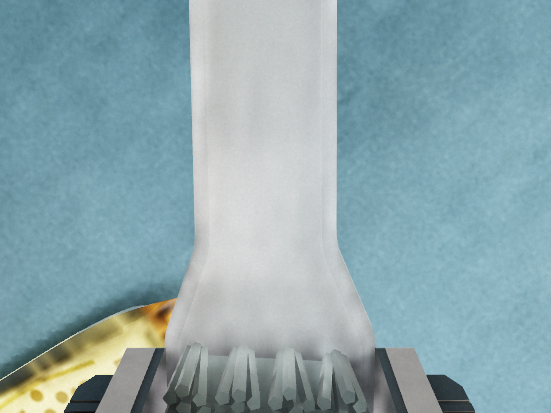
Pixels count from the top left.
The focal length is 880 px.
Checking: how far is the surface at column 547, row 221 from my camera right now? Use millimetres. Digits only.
288

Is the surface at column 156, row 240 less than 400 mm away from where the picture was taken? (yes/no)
yes

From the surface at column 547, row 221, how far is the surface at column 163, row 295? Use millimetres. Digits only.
129

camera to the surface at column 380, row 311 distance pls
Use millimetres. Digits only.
294

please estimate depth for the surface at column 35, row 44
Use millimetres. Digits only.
277

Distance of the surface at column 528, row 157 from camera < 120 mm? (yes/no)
no

